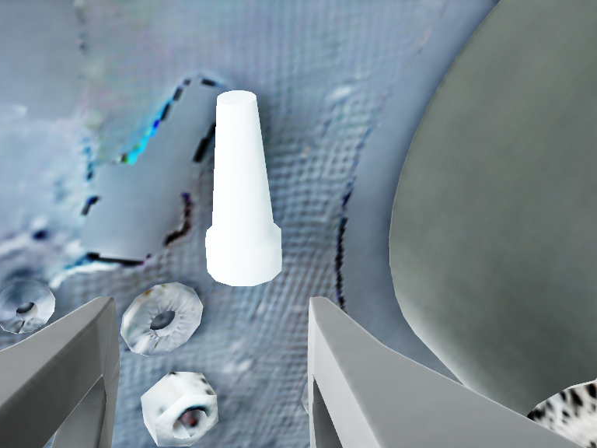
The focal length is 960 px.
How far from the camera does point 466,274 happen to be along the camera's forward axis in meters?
0.208

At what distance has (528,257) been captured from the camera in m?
0.191

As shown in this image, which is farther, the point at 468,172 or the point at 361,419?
the point at 468,172

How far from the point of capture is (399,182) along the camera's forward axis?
0.224 metres

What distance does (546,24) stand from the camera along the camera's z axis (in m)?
0.198

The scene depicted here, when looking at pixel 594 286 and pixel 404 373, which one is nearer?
pixel 404 373

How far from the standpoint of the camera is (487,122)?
201 millimetres

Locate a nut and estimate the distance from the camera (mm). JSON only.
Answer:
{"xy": [185, 412], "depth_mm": 216}

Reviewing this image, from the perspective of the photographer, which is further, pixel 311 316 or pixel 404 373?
pixel 311 316

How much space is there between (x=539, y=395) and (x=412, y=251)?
1.79 inches

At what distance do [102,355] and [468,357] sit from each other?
0.104m

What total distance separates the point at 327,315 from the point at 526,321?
6.8 cm

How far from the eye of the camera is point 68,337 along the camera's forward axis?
125mm

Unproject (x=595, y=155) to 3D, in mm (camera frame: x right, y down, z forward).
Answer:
(56, -13, 181)

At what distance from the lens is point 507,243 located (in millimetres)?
196

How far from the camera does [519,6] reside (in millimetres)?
204

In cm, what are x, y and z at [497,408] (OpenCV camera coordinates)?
(2.0, 1.9, 9.8)
